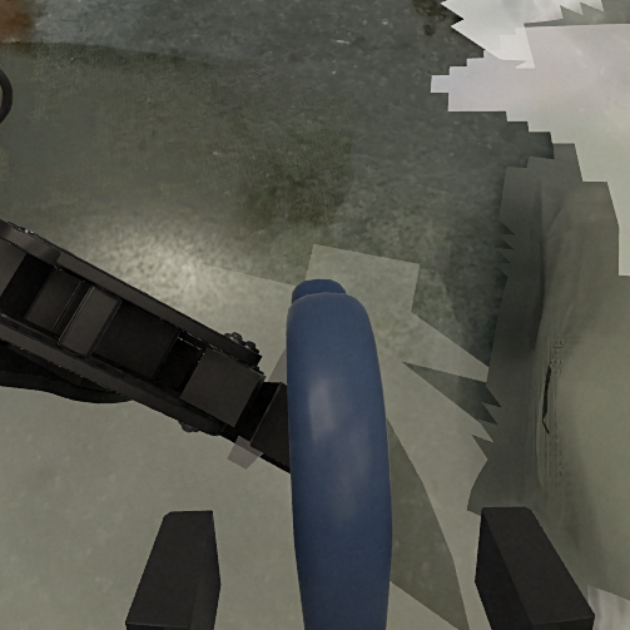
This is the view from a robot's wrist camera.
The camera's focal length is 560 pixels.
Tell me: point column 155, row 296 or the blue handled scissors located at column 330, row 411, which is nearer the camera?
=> Closer: the blue handled scissors located at column 330, row 411
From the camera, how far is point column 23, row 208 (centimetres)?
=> I'd estimate 33.7cm.
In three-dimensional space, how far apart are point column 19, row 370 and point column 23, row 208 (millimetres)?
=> They're about 281mm apart.
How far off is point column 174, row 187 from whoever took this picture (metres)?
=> About 0.346m.
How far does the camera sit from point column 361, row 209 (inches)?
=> It's roughly 13.7in from the lens.
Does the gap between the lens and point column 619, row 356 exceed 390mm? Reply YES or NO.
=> NO.
